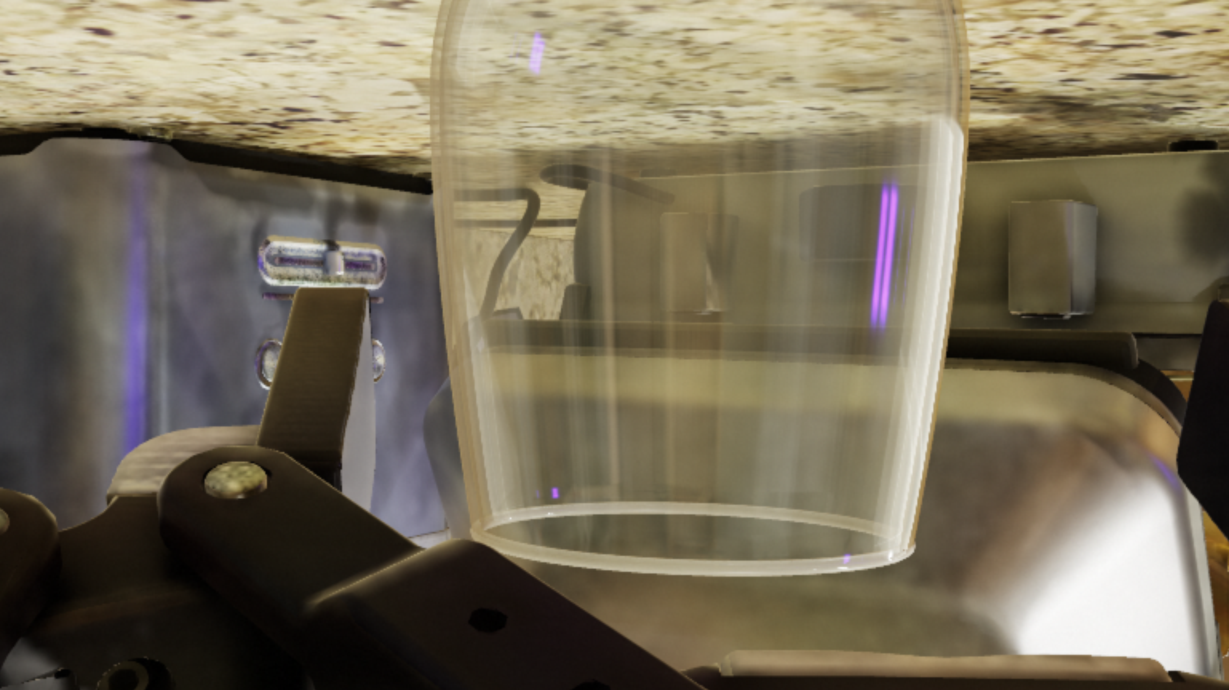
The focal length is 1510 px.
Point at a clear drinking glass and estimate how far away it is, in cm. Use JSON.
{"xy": [716, 296], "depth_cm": 19.9}
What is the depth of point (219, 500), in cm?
11.3
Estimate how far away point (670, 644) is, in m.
0.539
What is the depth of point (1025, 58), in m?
0.406
